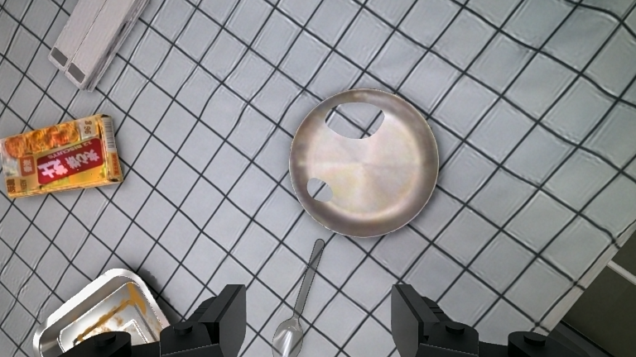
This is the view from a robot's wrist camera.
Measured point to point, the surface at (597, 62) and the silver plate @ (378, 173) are 19.9 cm apart.
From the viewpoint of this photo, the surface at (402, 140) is 33.9 cm away.
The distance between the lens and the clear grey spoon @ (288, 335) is 37.1 cm.
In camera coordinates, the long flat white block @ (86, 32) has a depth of 40.3 cm.
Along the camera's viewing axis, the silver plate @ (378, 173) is 34.5 cm out.
